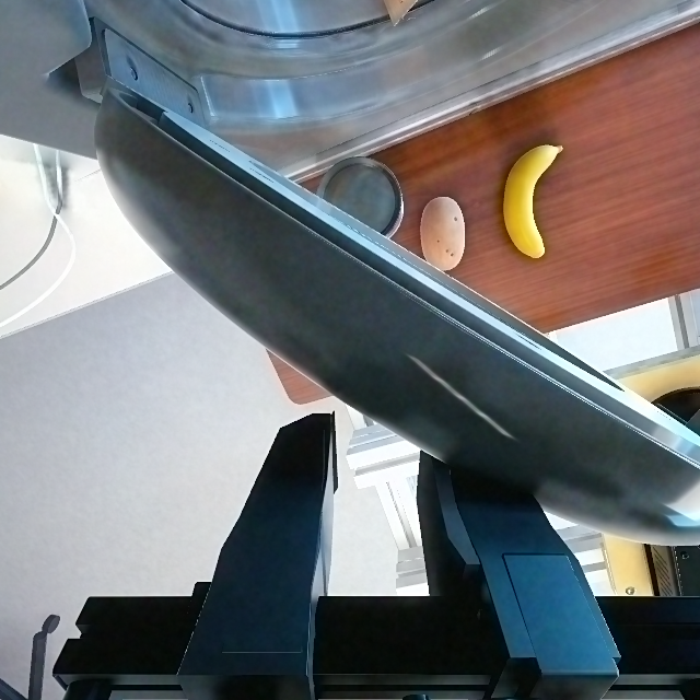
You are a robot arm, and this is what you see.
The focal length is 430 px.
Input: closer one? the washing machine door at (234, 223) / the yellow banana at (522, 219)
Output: It's the washing machine door.
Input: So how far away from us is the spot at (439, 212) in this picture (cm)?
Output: I'd say 35 centimetres.
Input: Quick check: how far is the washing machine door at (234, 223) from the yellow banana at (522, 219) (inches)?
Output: About 13 inches.
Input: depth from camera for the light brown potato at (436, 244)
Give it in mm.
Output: That's 354 millimetres.
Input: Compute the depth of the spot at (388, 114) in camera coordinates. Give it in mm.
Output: 309 millimetres.
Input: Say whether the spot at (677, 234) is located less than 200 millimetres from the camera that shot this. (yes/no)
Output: no
